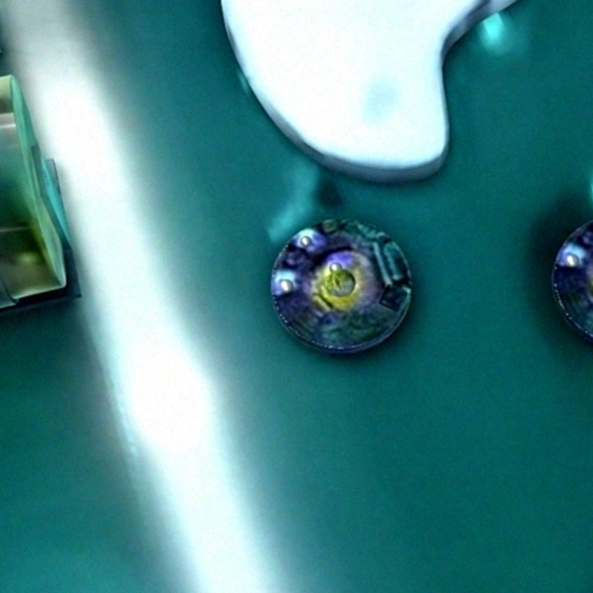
Operator: What's the 3D distance the round circuit board at x=348, y=312 to the spot at pixel x=28, y=219?
Robot: 9.8 centimeters
Operator: Find the distance between the round circuit board at x=348, y=312 and the camera.
Robot: 48.7 centimeters
Operator: Please give distance of the spot at pixel x=165, y=494 from the spot at pixel x=376, y=552.
Robot: 6.1 centimeters
Operator: What is the depth value of the spot at pixel x=317, y=153?
Robot: 50.4 centimeters
